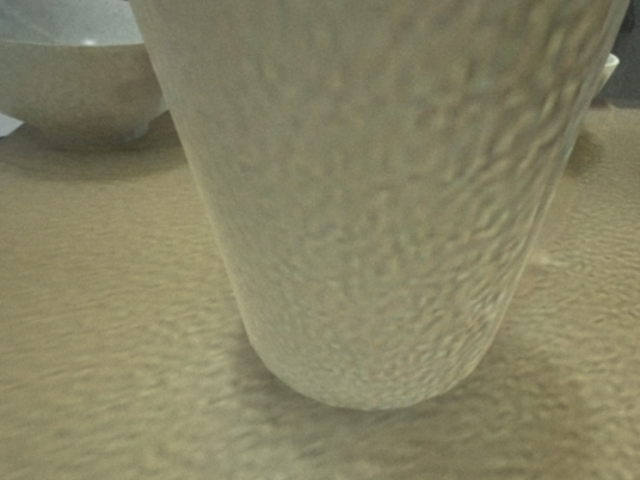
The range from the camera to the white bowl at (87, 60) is 191 millimetres.
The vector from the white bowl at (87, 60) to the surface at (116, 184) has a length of 46 millimetres.
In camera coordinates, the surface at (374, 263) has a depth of 65 millimetres.
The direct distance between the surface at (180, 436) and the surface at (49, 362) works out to 43 millimetres.
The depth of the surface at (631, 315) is 136 millimetres.
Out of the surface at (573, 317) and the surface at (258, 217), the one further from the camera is the surface at (573, 317).
